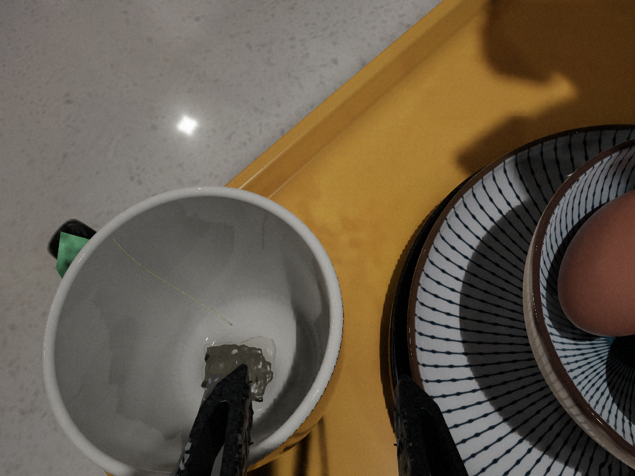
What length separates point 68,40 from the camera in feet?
1.11

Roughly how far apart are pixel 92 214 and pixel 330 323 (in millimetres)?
187

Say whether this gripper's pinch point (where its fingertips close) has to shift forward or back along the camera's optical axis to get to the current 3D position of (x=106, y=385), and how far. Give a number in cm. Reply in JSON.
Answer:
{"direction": "forward", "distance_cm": 7.5}

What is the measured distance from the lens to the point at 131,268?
197mm

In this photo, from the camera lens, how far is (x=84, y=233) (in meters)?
0.19

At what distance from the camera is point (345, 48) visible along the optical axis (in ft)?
1.04

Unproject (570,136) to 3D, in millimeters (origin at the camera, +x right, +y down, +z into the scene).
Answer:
(108, -44, 237)

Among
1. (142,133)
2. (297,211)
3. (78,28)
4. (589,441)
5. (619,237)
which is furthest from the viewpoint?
(78,28)

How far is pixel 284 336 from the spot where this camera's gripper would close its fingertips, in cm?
13.6

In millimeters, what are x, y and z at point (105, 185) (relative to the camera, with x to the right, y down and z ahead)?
(-114, -28, 299)

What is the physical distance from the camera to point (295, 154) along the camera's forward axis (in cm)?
28.2

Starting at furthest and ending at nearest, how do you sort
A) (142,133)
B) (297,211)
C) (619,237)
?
(142,133)
(297,211)
(619,237)

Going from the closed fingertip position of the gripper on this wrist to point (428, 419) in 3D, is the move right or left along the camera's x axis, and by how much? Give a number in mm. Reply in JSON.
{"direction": "right", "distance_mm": 20}

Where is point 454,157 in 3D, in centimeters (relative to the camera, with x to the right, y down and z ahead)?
(7.0, -4.1, 28.2)

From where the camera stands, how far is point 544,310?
0.660ft

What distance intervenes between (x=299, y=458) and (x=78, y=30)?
0.925 feet

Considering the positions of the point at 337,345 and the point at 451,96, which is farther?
the point at 451,96

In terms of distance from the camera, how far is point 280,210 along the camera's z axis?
17.1 cm

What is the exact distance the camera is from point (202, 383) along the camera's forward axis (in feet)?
0.77

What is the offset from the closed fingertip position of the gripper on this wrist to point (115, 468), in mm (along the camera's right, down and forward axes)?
(-55, 33, 33)

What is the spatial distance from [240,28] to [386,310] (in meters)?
0.19

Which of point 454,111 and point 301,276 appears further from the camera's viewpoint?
point 454,111

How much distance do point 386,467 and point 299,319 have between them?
0.236 ft

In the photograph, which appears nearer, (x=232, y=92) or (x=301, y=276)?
(x=301, y=276)

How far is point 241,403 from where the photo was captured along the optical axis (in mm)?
102

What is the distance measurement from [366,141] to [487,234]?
86mm

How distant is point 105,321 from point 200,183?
4.61 inches
